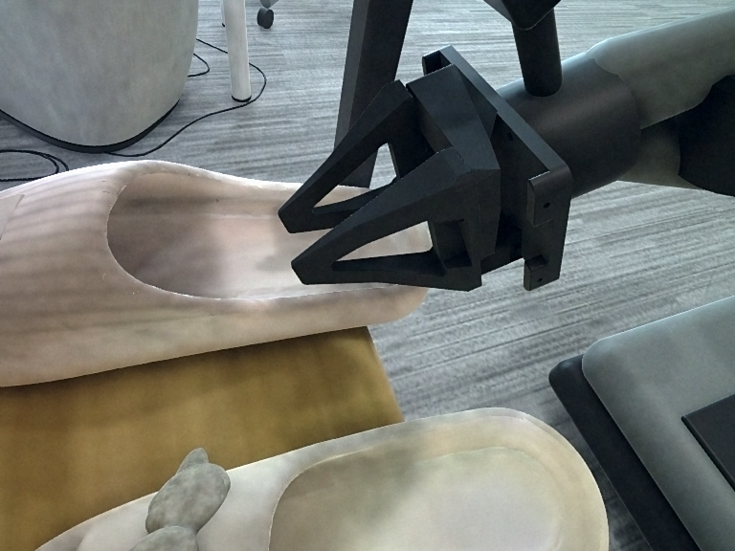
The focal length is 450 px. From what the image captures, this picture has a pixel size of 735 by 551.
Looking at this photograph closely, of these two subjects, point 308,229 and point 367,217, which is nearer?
point 367,217

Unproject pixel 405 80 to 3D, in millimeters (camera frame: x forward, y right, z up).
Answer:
(1348, 113, 580)

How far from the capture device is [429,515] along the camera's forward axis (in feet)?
0.606

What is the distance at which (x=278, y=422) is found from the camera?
224 millimetres

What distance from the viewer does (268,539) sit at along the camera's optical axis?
13.0 centimetres

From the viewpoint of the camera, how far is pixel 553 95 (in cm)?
17.4

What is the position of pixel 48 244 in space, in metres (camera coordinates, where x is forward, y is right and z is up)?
(0.184, -0.130, 0.013)

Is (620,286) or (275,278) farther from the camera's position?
(620,286)

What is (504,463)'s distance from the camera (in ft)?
0.660

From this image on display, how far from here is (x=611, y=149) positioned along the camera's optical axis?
0.176 metres

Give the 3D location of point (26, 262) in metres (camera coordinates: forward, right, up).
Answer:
(0.183, -0.138, 0.005)

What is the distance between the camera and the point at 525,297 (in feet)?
3.037

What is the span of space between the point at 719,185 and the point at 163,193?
0.275 metres

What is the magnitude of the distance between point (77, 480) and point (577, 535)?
0.214m

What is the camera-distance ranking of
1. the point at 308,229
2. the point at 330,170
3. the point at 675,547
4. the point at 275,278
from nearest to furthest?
the point at 330,170, the point at 308,229, the point at 275,278, the point at 675,547

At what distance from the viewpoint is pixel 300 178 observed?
103.1cm

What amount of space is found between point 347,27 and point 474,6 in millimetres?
585

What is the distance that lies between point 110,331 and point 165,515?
95 mm

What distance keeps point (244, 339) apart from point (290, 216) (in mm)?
69

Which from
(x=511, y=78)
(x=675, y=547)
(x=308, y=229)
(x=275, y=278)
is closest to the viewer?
(x=308, y=229)

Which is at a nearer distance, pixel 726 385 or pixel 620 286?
pixel 726 385

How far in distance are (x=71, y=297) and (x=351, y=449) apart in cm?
12.9

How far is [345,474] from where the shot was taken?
19.0cm
